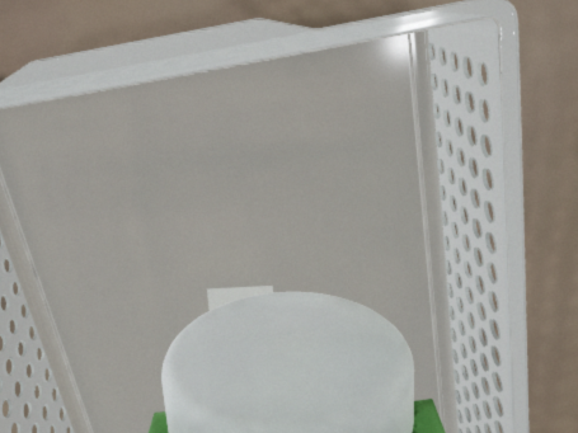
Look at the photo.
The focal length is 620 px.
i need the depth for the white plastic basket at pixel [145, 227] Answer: 10.9 inches
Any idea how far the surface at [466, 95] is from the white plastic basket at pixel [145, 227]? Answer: 5.8 inches
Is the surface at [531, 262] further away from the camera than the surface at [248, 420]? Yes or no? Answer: Yes
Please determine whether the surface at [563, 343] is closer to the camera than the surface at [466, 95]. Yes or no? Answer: No
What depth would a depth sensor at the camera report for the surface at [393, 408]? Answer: 4.6 inches
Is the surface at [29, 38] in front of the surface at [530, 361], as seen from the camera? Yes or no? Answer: Yes
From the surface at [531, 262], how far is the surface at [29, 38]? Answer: 9.5 inches
